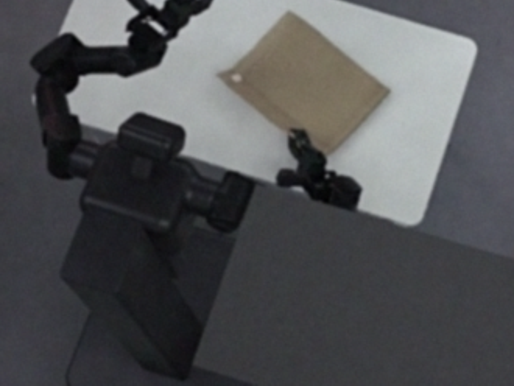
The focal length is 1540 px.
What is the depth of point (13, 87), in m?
5.358
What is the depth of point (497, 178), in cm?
523.3
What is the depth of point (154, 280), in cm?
394.7
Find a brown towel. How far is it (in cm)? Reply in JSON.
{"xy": [326, 78], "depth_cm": 449.5}
